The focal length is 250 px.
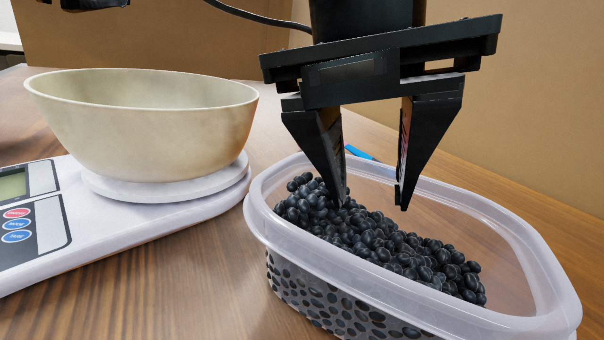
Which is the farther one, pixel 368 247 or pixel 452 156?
pixel 452 156

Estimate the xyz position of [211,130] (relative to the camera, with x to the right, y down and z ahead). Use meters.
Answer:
(-0.065, -0.029, 0.180)

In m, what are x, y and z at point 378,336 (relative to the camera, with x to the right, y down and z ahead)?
(0.038, 0.082, 0.123)

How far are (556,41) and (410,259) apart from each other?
440 mm

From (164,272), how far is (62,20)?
90.3 centimetres

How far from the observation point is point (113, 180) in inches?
7.81

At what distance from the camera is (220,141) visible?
19.3 cm

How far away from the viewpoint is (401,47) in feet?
0.335

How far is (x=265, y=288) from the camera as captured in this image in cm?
17.2

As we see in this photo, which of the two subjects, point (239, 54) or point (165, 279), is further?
point (239, 54)

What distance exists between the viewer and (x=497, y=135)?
17.01 inches

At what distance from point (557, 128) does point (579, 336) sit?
32.0cm

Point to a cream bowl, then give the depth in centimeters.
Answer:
(141, 103), 27.8 centimeters

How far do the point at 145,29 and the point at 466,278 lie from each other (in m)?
0.999

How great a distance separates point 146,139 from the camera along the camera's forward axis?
6.34 inches

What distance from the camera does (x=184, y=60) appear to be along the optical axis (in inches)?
34.09

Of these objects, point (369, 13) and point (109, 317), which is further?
point (109, 317)

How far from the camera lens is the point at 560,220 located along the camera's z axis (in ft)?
1.033
